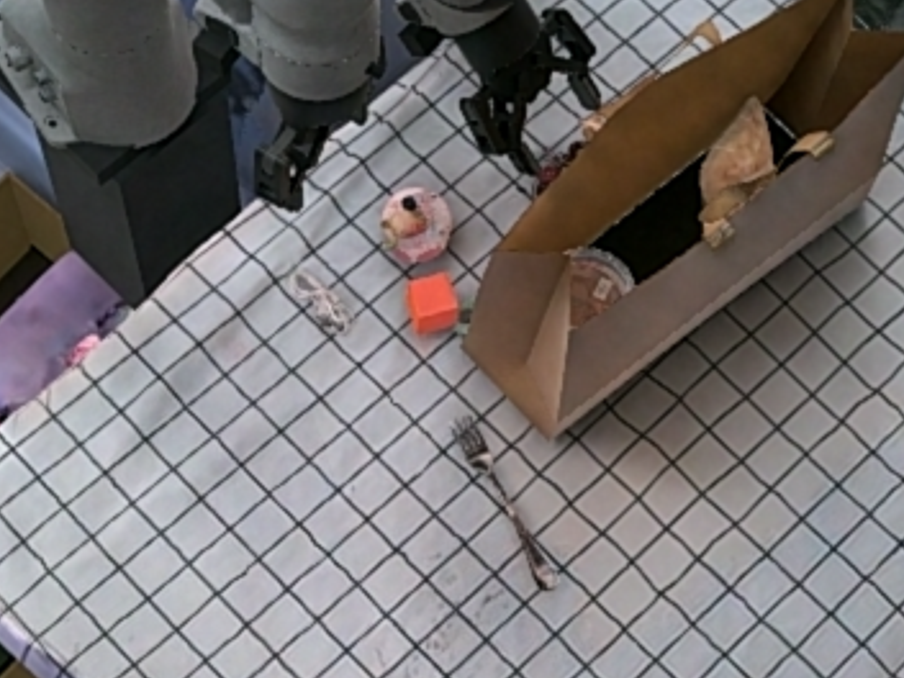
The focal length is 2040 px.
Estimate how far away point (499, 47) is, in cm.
180.5
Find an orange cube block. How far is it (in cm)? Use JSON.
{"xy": [430, 301], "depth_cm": 186.9}
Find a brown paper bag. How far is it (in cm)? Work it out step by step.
Location: (851, 127)
Endpoints: (465, 354), (890, 30)
Span in pixels = √((890 − 465)² + (354 − 30)²) = 534 px
Real span ≈ 46.4 cm
Distance from the camera = focal length × real span ÷ span in pixels = 2040 × 46.4 ÷ 534 = 177.3 cm
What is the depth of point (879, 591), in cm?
180.9
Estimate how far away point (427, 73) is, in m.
2.001
